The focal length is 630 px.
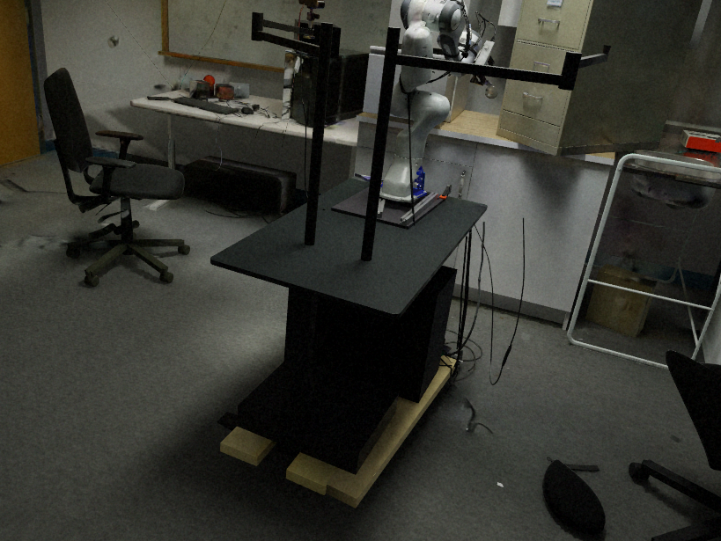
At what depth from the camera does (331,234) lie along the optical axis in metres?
2.120

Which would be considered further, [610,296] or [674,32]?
[610,296]

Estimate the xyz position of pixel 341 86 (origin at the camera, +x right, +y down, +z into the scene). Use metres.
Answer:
(-0.117, -1.097, 3.739)

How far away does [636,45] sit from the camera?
2.748 metres

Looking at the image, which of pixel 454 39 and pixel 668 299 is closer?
pixel 454 39

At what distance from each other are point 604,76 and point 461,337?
1282 mm

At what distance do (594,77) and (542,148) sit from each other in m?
0.351

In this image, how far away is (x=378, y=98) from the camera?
9.767 feet

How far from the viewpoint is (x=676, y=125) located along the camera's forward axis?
11.837ft

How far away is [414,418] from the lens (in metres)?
2.266

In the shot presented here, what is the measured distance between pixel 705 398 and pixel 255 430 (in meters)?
1.412

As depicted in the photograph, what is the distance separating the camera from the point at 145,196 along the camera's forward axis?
10.124 feet

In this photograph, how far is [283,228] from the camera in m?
2.125

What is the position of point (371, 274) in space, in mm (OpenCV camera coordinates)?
(30, 13, 1863)

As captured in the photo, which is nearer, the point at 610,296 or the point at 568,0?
the point at 568,0

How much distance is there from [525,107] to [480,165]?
34.4cm

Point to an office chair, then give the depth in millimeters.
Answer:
(129,186), 3148 millimeters

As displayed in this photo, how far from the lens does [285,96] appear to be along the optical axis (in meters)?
3.645
